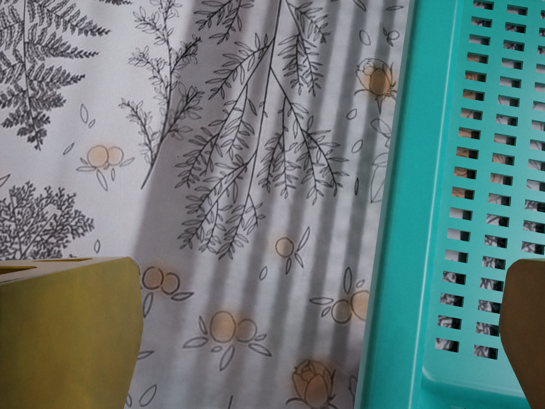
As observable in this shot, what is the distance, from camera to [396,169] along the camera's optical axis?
0.118 meters

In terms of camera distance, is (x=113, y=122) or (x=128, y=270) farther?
(x=113, y=122)

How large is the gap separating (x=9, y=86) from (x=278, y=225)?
142 mm

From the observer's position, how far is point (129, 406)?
20.8 centimetres

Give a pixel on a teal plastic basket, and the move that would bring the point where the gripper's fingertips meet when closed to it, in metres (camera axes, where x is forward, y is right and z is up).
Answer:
(434, 97), offset (0.040, 0.031, 0.040)

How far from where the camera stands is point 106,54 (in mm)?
240

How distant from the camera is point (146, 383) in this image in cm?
21.0

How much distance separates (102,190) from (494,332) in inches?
7.13

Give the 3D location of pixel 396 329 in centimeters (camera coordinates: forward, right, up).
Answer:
(11.0, 2.7, -2.7)

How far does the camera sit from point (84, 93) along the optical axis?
0.774ft

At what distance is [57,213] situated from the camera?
22.5 centimetres

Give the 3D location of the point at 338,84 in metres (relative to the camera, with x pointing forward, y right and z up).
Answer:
(0.237, 0.031, 0.056)

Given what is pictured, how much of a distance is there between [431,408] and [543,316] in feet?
0.411

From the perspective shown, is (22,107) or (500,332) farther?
(22,107)

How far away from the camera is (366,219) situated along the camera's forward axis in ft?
0.736

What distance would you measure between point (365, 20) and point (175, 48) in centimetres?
9.2

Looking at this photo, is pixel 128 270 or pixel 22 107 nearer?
pixel 128 270

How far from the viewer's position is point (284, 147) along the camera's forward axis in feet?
0.758
